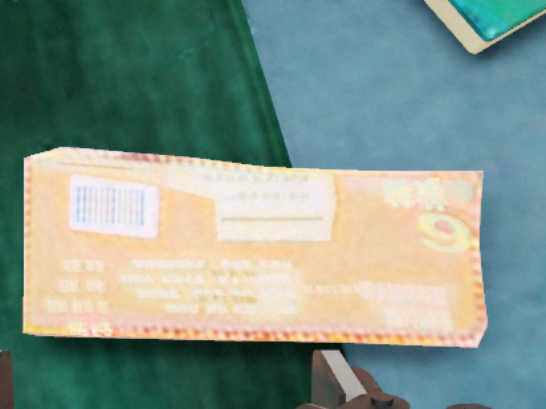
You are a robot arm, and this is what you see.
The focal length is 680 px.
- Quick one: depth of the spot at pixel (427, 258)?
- roughly 13.1 inches
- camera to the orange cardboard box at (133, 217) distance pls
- roughly 12.6 inches
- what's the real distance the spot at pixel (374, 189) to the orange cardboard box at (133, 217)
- roughly 4.6 inches
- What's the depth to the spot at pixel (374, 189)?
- roughly 13.2 inches
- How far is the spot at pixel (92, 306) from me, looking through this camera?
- roughly 12.3 inches
